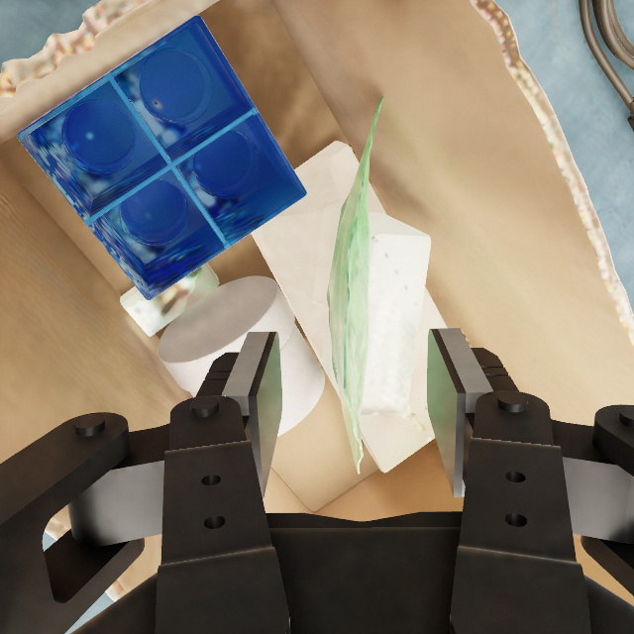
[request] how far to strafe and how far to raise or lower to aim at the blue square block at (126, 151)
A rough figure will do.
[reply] 0.09 m left / 0.04 m up
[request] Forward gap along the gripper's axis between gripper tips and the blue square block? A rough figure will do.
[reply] 0.12 m
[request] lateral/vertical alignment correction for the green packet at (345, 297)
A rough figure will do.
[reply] 0.00 m left / 0.01 m up
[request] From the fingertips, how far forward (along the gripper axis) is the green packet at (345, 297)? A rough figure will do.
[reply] 0.03 m
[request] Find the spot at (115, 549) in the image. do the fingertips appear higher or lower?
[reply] Higher
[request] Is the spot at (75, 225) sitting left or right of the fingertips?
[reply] Left
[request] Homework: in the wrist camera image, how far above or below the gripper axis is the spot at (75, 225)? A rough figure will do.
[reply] 0.01 m up
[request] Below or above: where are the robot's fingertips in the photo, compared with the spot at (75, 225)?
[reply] Below
